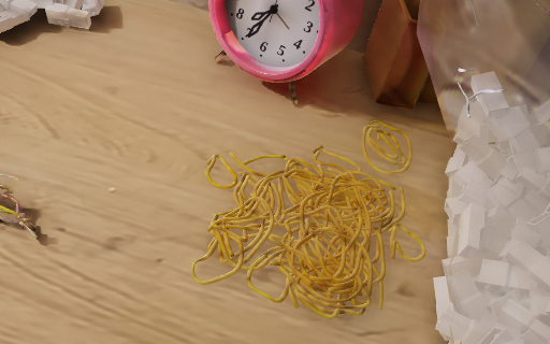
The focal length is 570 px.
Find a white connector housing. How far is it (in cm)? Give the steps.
Pixel: (67, 12)
Edge pixels: (45, 11), (90, 19)
Span in pixels = sqrt((90 - 45)**2 + (19 - 11)**2) = 46 px
Actual span ~ 3.0 cm
Depth = focal length * actual span / span in pixels = 570 * 3.0 / 46 = 37.2 cm
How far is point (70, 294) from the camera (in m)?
0.26
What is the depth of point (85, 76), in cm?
36.6
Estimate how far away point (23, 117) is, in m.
0.33
